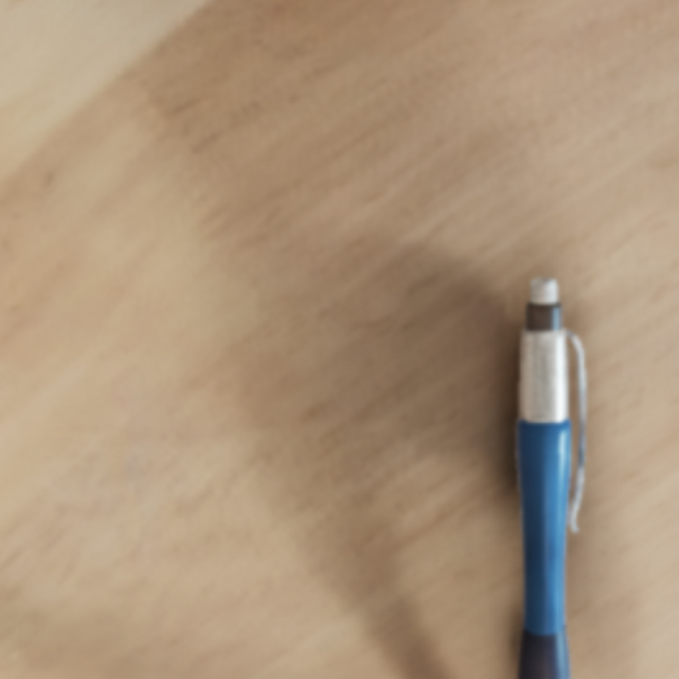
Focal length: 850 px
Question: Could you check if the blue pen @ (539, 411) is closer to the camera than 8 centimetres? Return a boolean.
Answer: False

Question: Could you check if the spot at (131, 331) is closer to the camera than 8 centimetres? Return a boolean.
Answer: False

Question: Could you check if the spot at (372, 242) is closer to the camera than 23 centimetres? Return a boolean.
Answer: True

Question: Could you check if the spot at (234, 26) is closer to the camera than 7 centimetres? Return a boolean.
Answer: False

